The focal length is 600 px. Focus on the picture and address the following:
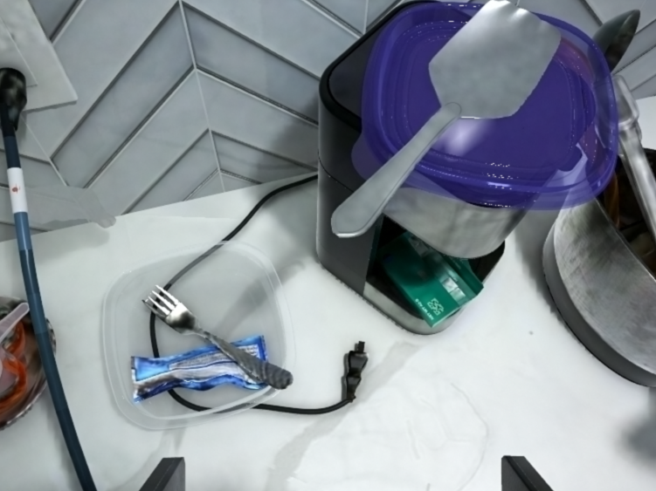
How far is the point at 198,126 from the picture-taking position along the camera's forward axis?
1.866 ft

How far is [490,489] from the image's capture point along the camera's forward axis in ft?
1.738

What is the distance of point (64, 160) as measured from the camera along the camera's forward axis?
55.8cm

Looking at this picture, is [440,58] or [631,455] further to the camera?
[631,455]

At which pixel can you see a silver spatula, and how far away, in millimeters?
[476,62], 420 millimeters

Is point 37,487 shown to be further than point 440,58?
Yes

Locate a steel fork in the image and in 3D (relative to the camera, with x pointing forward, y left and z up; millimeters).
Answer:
(274, 374), at (527, 47, -114)

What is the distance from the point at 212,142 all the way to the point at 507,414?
38.8 centimetres

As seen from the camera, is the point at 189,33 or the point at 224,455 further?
the point at 224,455

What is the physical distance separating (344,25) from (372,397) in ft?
1.110

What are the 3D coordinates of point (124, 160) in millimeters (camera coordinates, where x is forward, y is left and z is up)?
(581, 197, 82)

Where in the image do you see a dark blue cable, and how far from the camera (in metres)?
[91,208], 0.548 metres

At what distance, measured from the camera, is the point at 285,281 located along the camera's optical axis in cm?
62.2

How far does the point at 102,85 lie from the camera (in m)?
0.495

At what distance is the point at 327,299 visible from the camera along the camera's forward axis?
61.3cm

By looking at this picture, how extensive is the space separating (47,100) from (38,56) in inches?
1.83

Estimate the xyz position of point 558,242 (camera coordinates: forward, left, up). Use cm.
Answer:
(58.2, -22.5, 0.3)

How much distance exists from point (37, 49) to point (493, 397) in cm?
48.8

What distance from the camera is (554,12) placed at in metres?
0.574

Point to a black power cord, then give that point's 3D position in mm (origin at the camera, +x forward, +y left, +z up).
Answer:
(357,365), at (563, -28, -114)

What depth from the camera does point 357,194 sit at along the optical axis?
1.175ft
